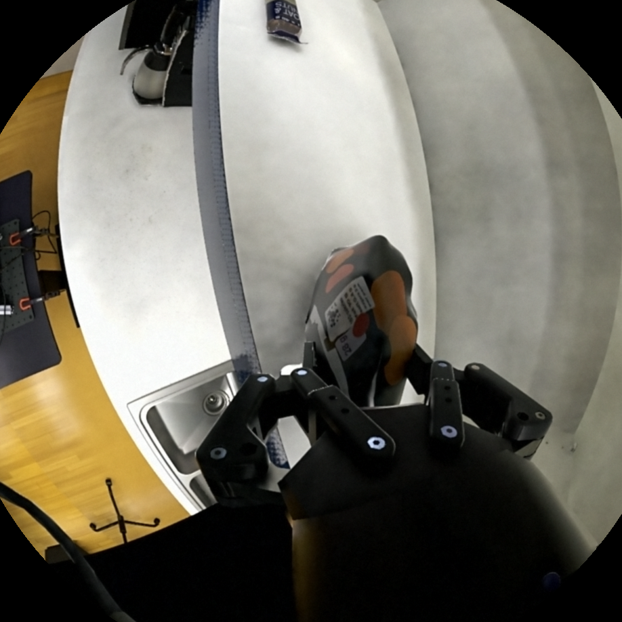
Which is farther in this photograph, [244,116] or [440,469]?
[244,116]

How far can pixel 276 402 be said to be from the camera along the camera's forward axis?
0.362 feet

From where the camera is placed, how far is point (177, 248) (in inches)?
27.04

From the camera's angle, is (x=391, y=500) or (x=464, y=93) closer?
(x=391, y=500)

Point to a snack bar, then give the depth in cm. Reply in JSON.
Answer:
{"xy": [288, 33], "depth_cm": 13.3}

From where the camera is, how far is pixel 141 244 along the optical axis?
609mm

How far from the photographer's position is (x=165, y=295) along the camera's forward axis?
68.3 cm

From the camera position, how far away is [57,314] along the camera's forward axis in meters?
0.941

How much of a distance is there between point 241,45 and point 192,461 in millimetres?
1208

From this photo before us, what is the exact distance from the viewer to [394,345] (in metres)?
0.133

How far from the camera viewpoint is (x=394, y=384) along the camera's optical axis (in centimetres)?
13.6

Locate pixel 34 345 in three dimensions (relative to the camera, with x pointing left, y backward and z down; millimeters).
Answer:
(812, -408, 95)

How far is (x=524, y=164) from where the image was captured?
21.3 cm

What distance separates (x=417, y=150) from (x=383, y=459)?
1.346 ft

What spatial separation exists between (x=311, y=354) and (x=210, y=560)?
283mm

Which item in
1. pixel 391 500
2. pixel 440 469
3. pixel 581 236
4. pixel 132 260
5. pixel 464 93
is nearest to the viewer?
pixel 391 500

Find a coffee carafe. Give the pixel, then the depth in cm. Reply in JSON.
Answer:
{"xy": [150, 88], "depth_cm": 43.8}

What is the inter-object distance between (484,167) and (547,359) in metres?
0.303

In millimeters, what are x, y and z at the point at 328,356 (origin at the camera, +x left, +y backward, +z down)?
(-10, -147, 27)
